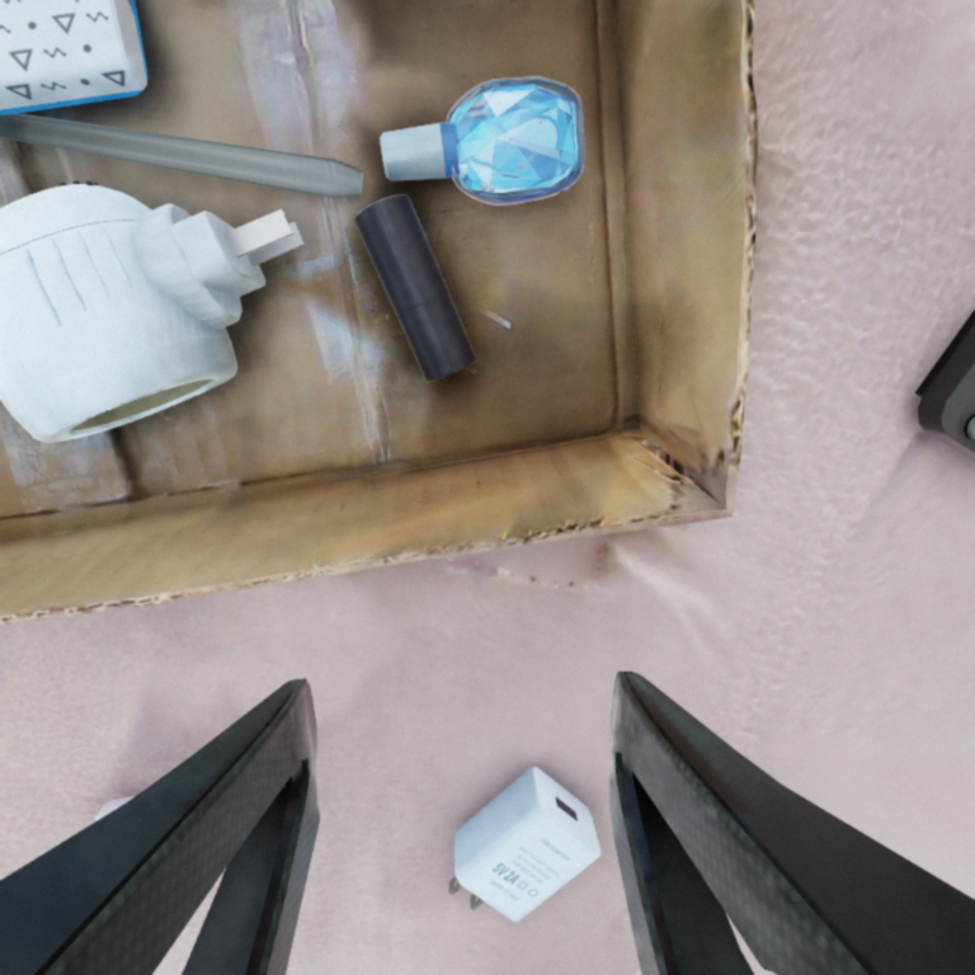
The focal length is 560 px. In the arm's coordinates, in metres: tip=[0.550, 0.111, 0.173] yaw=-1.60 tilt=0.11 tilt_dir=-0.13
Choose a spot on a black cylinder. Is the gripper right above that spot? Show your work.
Black cylinder: pixel (425, 285)
Going straight down, the gripper lands at: (458, 502)
Gap right in the image ≈ -0.009 m
Gap up in the image ≈ 0.073 m
Image right, in the arm's axes = (cos(yaw), sin(yaw)) = (cos(-1.60), sin(-1.60)) = (-0.029, -1.000)
Image up, in the arm's axes = (-sin(yaw), cos(yaw)) = (1.000, -0.029)
Move = gap right × image right + gap up × image up = -0.009 × (-0.029, -1.000) + 0.073 × (1.000, -0.029) = (0.073, 0.007) m
Target = tip + move = (0.550, 0.111) + (0.073, 0.007) = (0.623, 0.118) m
Length of the move = √(0.073² + 0.007²) = 0.073 m
Lined up (within 0.02 m)? 0.073 ≥ 0.02, so no
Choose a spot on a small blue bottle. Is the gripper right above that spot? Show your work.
Small blue bottle: pixel (486, 154)
Going straight down, the gripper lands at: (458, 502)
Gap right in the image ≈ 0.009 m
Gap up in the image ≈ 0.107 m
Image right, in the arm's axes = (cos(yaw), sin(yaw)) = (cos(-1.60), sin(-1.60)) = (-0.029, -1.000)
Image up, in the arm's axes = (-sin(yaw), cos(yaw)) = (1.000, -0.029)
Move = gap right × image right + gap up × image up = 0.009 × (-0.029, -1.000) + 0.107 × (1.000, -0.029) = (0.107, -0.012) m
Target = tip + move = (0.550, 0.111) + (0.107, -0.012) = (0.657, 0.099) m
Length of the move = √(0.107² + (-0.012)²) = 0.108 m
Lined up (within 0.02 m)? 0.108 ≥ 0.02, so no
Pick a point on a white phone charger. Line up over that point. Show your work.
White phone charger: pixel (551, 851)
Going straight down, the gripper lands at: (458, 502)
Gap right in the image ≈ 0.034 m
Gap up in the image ≈ -0.135 m
Image right, in the arm's axes = (cos(yaw), sin(yaw)) = (cos(-1.60), sin(-1.60)) = (-0.029, -1.000)
Image up, in the arm's axes = (-sin(yaw), cos(yaw)) = (1.000, -0.029)
Move = gap right × image right + gap up × image up = 0.034 × (-0.029, -1.000) + (-0.135) × (1.000, -0.029) = (-0.136, -0.030) m
Target = tip + move = (0.550, 0.111) + (-0.136, -0.030) = (0.414, 0.081) m
Length of the move = √((-0.136)² + (-0.030)²) = 0.139 m
Already lined up (within 0.02 m)? 0.139 ≥ 0.02, so no
